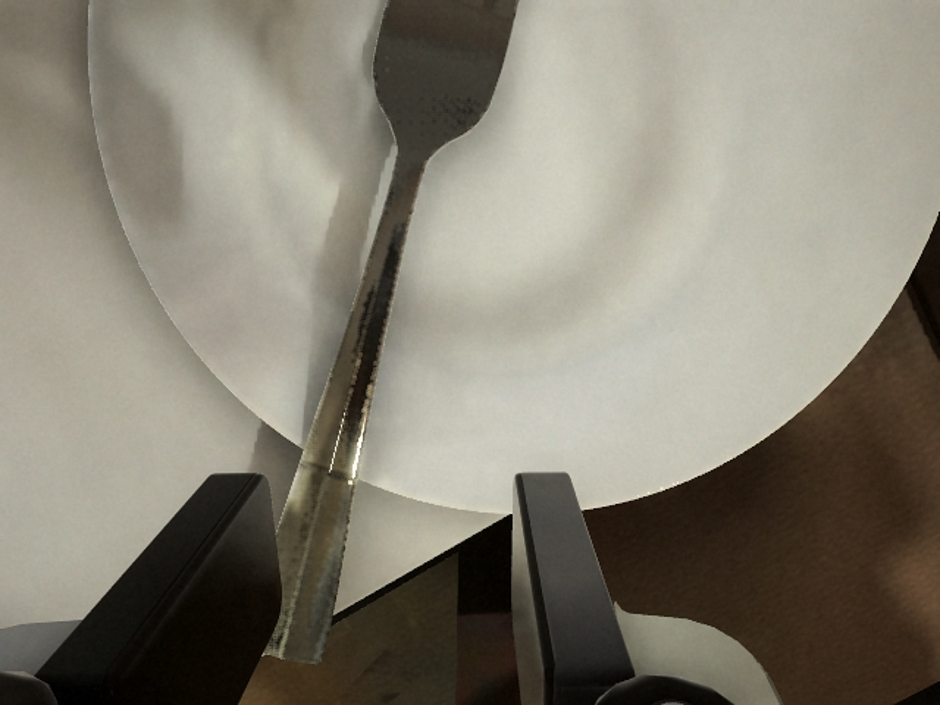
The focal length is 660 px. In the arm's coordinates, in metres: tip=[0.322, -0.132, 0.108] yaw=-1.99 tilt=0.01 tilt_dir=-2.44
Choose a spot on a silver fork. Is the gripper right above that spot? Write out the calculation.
Silver fork: pixel (454, 53)
Where the gripper would land: (424, 380)
Offset right in the picture: about 0.008 m
Offset up in the picture: about 0.071 m
Picture right, in the arm's axes = (cos(yaw), sin(yaw)) = (cos(-1.99), sin(-1.99)) = (-0.407, -0.913)
Picture up, in the arm's axes = (-sin(yaw), cos(yaw)) = (0.913, -0.407)
Move = offset right * picture right + offset up * picture up = 0.008 * (-0.407, -0.913) + 0.071 * (0.913, -0.407) = (0.062, -0.036) m
New position = tip + move = (0.322, -0.132) + (0.062, -0.036) = (0.384, -0.168) m
Distance to move = sqrt(0.062^2 + (-0.036)^2) = 0.072 m
Lined up (within 0.02 m)? 0.072 >= 0.02, so no
